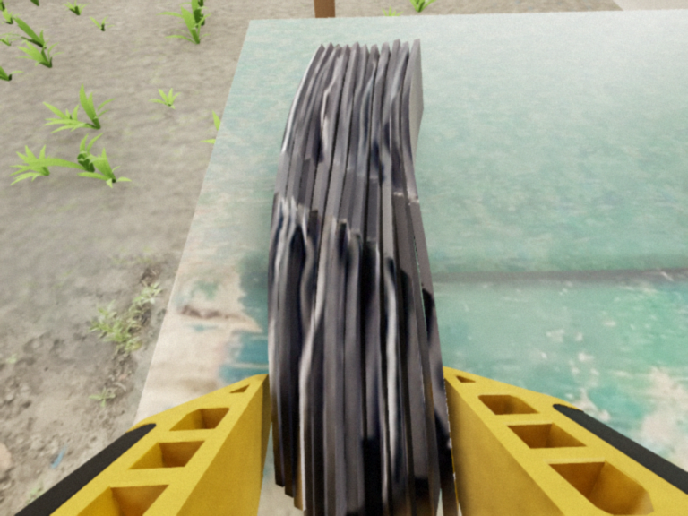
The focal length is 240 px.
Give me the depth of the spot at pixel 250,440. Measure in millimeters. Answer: About 66 millimeters
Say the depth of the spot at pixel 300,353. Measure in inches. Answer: About 3.0 inches
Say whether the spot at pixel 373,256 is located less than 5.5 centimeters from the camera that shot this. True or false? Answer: False
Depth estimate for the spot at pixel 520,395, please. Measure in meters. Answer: About 0.065 meters
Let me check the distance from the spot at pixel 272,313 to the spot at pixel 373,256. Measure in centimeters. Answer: About 3.9 centimeters
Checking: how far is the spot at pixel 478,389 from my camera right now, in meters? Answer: About 0.069 meters
